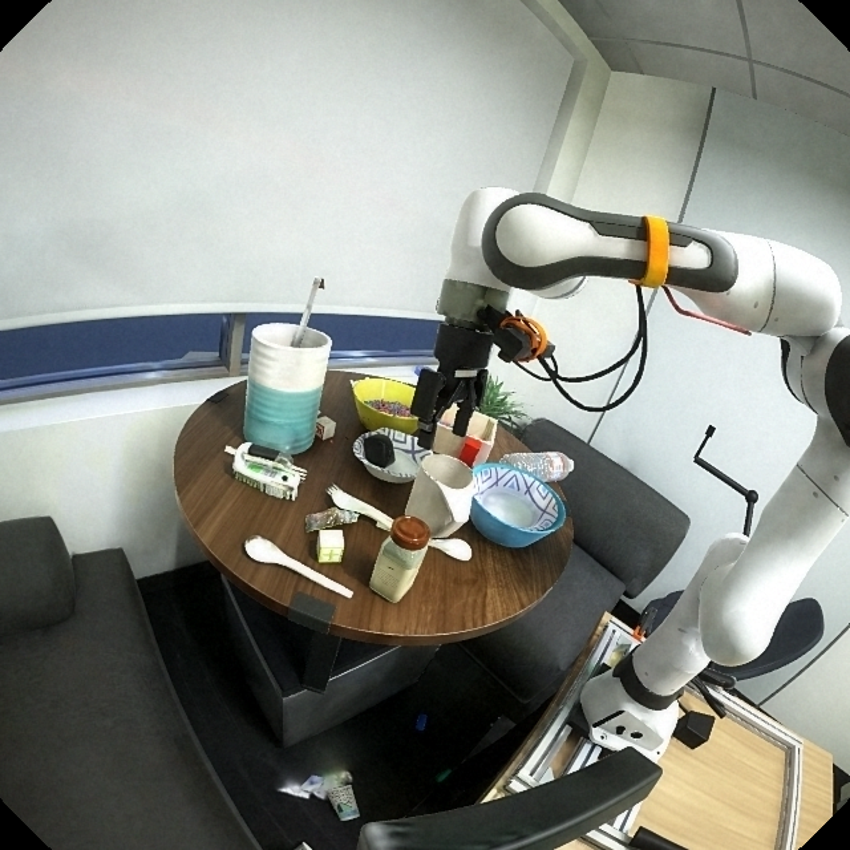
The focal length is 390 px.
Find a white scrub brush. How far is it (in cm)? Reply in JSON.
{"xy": [256, 470], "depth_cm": 53.4}
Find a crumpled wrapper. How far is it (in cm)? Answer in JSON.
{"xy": [323, 518], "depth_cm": 52.2}
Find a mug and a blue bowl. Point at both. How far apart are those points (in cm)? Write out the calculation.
Mug: at (445, 494), depth ≈ 51.0 cm
Blue bowl: at (496, 531), depth ≈ 56.2 cm
Gap across the image ≈ 10.4 cm
Depth gap = 56.2 - 51.0 = 5.2 cm
Total distance = sqrt(gap across the image^2 + depth gap^2) = sqrt(10.4^2 + 5.2^2) = 11.6 cm
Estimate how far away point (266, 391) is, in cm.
56.6
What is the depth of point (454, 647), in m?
1.46
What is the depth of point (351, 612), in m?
0.41
